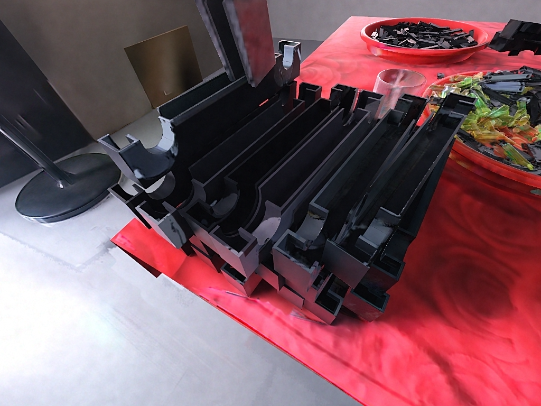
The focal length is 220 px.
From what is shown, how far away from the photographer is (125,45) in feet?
4.06

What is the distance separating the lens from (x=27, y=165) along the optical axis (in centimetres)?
111.6

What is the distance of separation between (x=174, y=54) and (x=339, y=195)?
181.7 centimetres

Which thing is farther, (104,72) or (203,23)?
(203,23)

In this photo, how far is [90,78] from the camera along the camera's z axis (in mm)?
1153

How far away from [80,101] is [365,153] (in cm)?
154.2

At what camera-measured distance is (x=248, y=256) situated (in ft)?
0.37

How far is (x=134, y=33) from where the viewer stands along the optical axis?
4.120 feet

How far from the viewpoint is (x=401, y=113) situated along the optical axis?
0.18 meters

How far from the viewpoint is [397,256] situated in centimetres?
14.7

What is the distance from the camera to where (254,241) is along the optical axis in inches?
4.38

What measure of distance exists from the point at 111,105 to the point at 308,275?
1.64 meters

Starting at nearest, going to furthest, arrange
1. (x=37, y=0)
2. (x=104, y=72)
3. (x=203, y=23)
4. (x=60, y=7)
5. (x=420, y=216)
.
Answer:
(x=420, y=216) < (x=37, y=0) < (x=60, y=7) < (x=104, y=72) < (x=203, y=23)

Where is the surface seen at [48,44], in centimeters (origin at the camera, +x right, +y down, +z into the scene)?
(-100.6, -71.8, 98.3)

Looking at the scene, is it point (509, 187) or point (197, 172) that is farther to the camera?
point (509, 187)

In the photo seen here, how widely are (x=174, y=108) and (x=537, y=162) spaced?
377 millimetres

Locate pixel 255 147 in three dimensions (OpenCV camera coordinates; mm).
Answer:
(-11, -43, 165)
